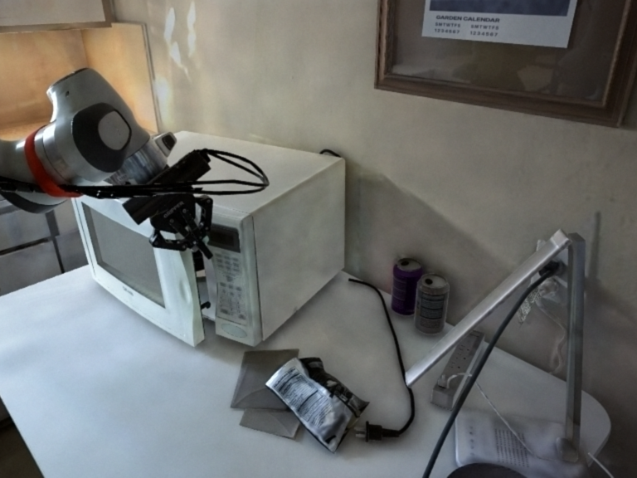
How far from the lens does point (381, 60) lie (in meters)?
1.037

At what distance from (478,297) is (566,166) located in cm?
33.4

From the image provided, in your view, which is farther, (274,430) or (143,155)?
(274,430)

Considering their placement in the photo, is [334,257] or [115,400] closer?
[115,400]

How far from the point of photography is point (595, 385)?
96.5 cm

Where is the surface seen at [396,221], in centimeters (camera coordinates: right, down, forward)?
(17.5, -4.1, 117.9)

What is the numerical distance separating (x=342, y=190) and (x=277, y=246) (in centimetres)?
27.1

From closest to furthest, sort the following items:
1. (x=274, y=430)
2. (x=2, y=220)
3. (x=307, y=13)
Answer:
(x=274, y=430) < (x=307, y=13) < (x=2, y=220)

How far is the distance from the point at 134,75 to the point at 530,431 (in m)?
1.663

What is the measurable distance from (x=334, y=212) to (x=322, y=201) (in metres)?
0.076

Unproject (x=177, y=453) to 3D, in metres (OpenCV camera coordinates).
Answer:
(-0.233, 0.355, 0.844)

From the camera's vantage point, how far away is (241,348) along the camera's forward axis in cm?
108.1

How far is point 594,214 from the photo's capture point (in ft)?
2.839

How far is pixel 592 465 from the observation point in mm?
1027

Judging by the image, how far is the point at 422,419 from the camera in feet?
2.985

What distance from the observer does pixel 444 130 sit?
3.315 feet

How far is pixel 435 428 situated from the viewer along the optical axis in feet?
2.926
